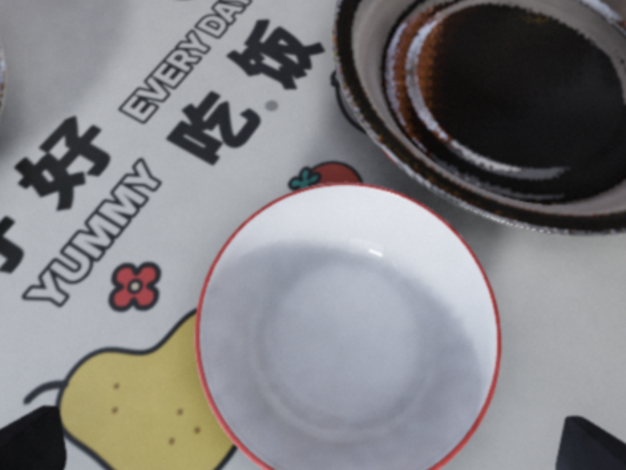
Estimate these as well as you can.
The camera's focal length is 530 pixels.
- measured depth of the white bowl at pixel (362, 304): 18 centimeters
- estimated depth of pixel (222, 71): 22 centimeters
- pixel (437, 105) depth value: 21 centimeters
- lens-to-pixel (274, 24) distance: 23 centimeters
